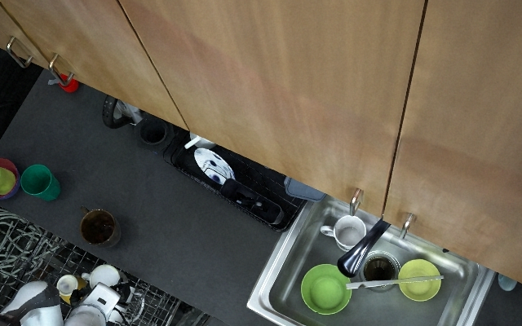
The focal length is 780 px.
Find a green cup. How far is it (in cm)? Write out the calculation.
Pixel: (40, 181)
Endpoints: (36, 196), (47, 167)
Apparent size = sqrt((47 - 36)**2 + (196 - 167)**2) = 31 px
Physical size ~ 8.5 cm
Distance from the camera = focal length * physical size / apparent size = 780 * 8.5 / 31 = 213.9 cm
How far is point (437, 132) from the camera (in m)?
1.03
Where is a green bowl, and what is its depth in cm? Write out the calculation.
Pixel: (333, 291)
Endpoints: (307, 271), (344, 307)
Apparent size = sqrt((344 - 307)**2 + (307 - 271)**2) = 52 px
Physical size ~ 13.9 cm
Distance from the camera = focal length * physical size / apparent size = 780 * 13.9 / 52 = 208.5 cm
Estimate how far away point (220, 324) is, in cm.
293.7
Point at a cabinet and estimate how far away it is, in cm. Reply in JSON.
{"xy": [13, 36], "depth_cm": 165.0}
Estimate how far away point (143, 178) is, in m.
2.23
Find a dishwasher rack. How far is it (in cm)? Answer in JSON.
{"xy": [26, 266], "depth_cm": 249.1}
